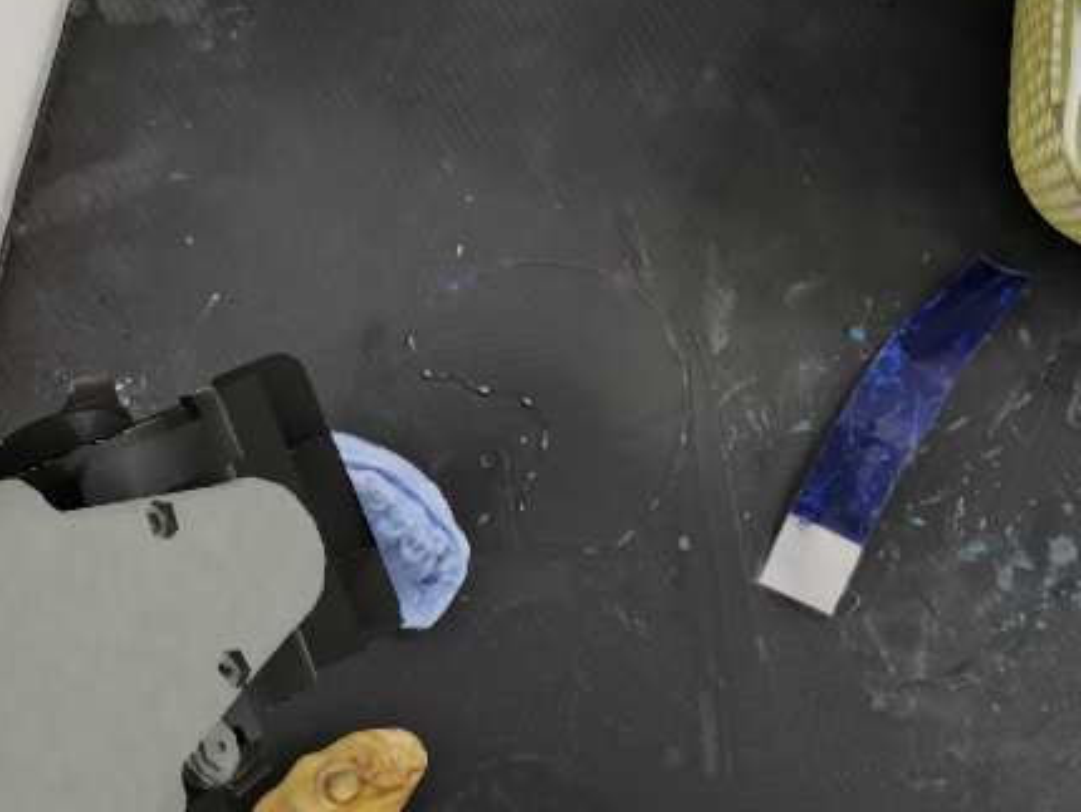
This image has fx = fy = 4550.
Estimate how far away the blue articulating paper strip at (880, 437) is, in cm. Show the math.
True size ≈ 10.1 cm
Edge pixels: (787, 597), (987, 257)
Apparent size = √((987 - 787)² + (597 - 257)²) = 394 px
Depth = focal length · true size / apparent size = 4550 · 10.1 / 394 = 116.6 cm
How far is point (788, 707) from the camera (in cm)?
115.6
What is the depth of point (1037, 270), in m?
1.168
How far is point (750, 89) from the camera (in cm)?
116.6
